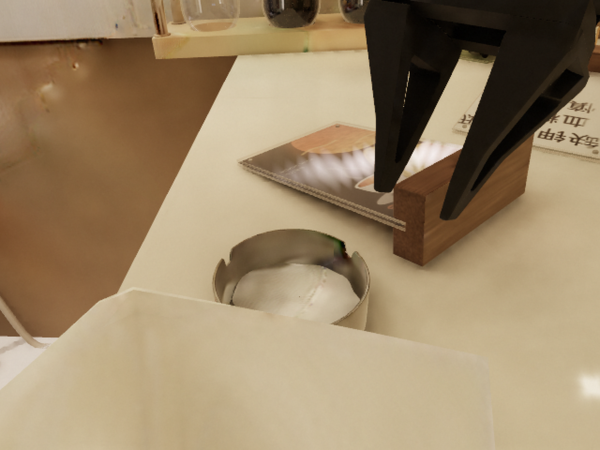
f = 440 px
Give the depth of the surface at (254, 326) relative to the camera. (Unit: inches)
2.9 in

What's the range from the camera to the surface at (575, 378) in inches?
8.4 in

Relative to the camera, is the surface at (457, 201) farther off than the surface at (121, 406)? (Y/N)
Y

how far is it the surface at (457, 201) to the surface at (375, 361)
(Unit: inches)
4.5 in

